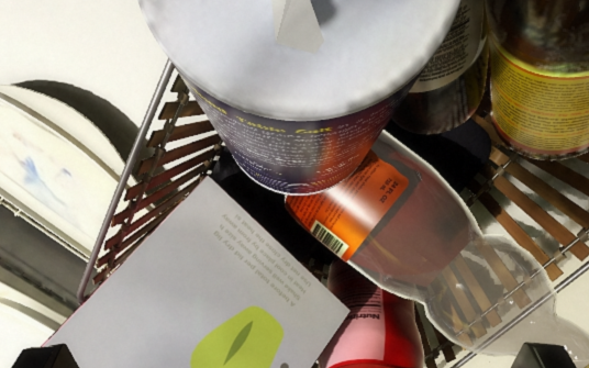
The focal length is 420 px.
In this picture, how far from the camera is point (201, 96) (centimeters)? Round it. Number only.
12

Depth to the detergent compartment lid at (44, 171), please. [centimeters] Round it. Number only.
31

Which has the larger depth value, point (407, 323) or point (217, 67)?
point (407, 323)

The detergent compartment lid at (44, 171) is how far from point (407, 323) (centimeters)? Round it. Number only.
28

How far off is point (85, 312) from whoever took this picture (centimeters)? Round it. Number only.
21

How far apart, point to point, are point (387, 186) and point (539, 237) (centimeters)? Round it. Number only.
20

